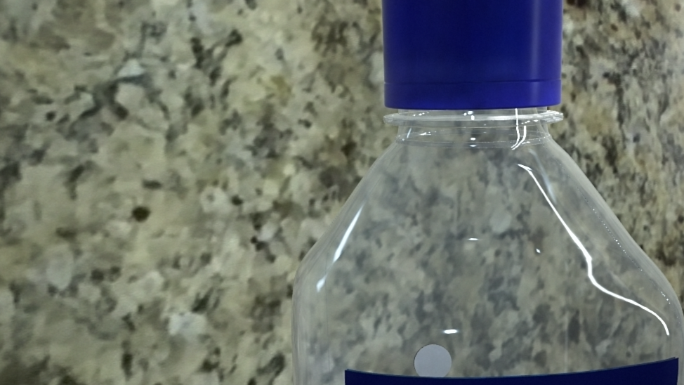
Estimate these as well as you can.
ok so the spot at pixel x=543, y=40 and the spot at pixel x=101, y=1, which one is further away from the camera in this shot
spot at pixel x=101, y=1
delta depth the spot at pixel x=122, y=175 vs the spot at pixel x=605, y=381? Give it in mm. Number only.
155
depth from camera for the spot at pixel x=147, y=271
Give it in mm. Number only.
271
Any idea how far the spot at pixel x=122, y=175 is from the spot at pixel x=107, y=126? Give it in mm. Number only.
17
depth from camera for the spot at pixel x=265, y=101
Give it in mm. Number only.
283
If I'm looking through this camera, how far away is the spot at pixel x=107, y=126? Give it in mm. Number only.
267
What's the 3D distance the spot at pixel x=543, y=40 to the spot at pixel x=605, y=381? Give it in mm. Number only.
52
